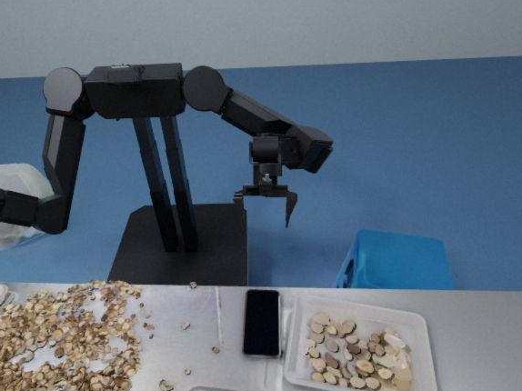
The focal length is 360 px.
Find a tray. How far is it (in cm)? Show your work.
Location: (416, 327)
Edges: (288, 339), (432, 364)
Size in pixels = √((432 − 288)² + (364 − 339)²) = 146 px
Physical size ≈ 27.3 cm
Distance from the camera = focal length × physical size / size in pixels = 360 × 27.3 / 146 = 67.3 cm
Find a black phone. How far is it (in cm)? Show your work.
Location: (262, 313)
Edges: (243, 324), (280, 324)
Size in pixels = 280 − 243 = 37 px
Physical size ≈ 7.8 cm
Distance from the camera = focal length × physical size / size in pixels = 360 × 7.8 / 37 = 75.9 cm
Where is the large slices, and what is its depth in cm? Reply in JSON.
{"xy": [386, 352], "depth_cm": 70.2}
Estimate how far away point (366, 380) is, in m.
0.670
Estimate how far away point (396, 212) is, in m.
2.127
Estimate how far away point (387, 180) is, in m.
2.359
